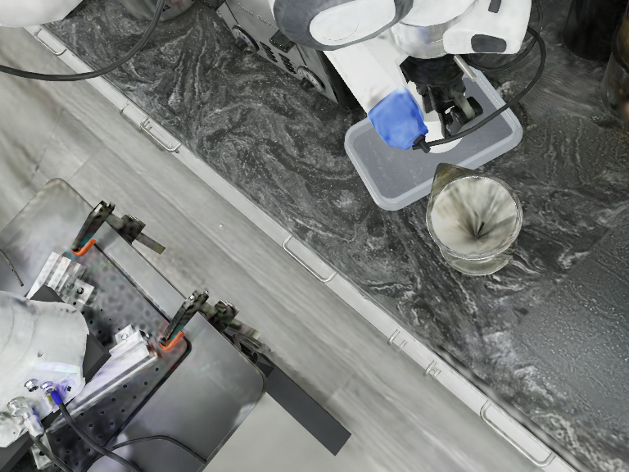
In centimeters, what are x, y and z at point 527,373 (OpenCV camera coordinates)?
(25.0, 16.2, 69.3)

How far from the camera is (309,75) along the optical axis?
0.839 metres

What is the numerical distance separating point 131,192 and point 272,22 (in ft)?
4.516

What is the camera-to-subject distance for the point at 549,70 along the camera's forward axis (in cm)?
81.8

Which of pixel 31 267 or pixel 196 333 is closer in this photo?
pixel 196 333

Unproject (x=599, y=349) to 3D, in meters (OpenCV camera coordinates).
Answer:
(0.331, 0.132, 0.681)

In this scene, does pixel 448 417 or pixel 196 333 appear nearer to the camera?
pixel 196 333

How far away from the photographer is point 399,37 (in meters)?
0.542

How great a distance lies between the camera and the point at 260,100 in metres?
0.931

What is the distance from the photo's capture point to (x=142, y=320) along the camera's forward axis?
96.6cm

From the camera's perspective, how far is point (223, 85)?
96.1 centimetres

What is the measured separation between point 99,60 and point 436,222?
692 millimetres

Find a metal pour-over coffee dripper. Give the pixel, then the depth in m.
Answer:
[465,218], 0.744 m

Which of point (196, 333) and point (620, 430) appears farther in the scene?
point (196, 333)

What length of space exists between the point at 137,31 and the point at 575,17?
28.21 inches

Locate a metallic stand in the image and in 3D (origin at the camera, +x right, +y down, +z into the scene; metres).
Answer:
[489,263], at (0.222, 0.035, 0.747)

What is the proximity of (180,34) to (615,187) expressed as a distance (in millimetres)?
729

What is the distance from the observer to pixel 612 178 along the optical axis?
29.30 inches

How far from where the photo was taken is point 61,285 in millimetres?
983
